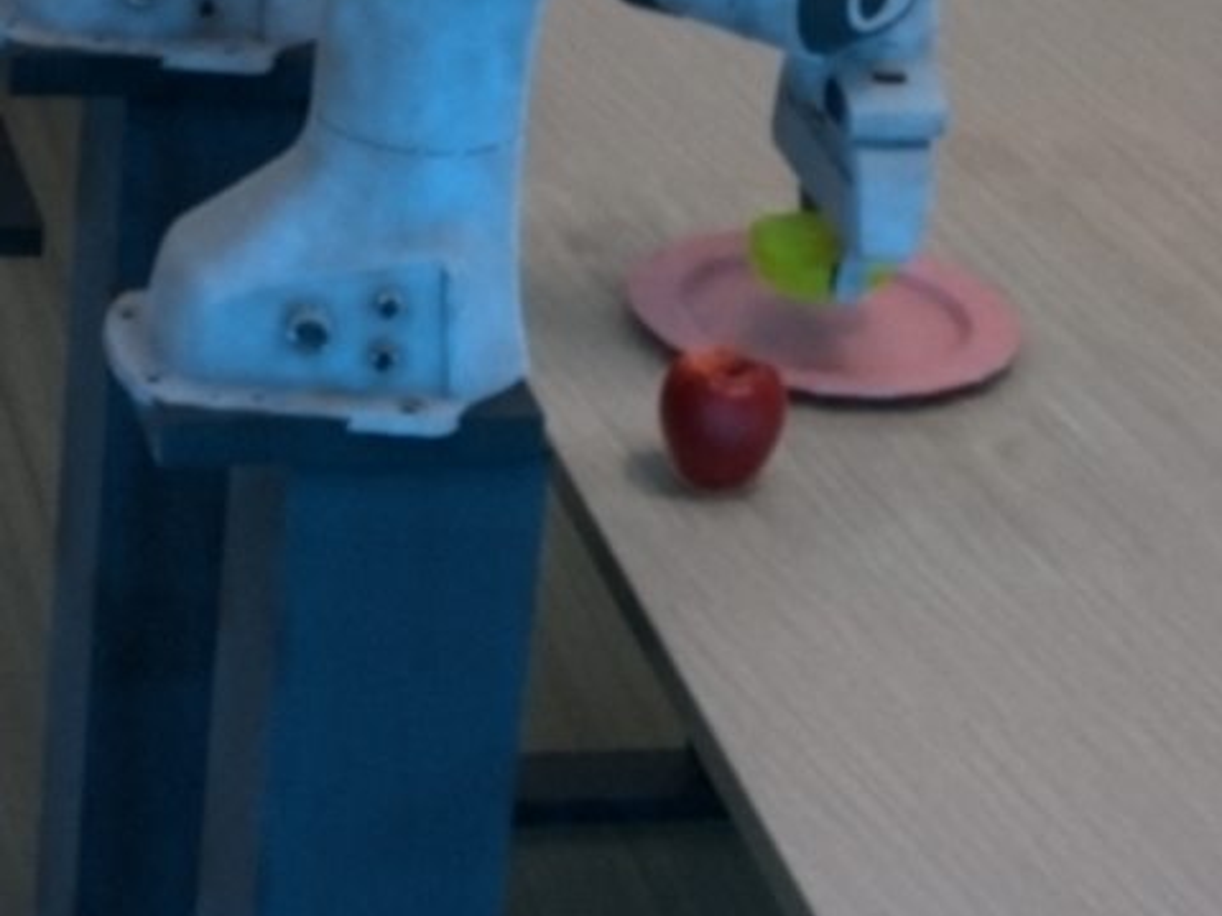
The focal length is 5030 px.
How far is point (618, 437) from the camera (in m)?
2.955
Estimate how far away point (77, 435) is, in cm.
322.5
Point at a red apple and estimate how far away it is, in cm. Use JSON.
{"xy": [736, 404], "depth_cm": 286.4}
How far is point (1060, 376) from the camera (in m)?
3.113
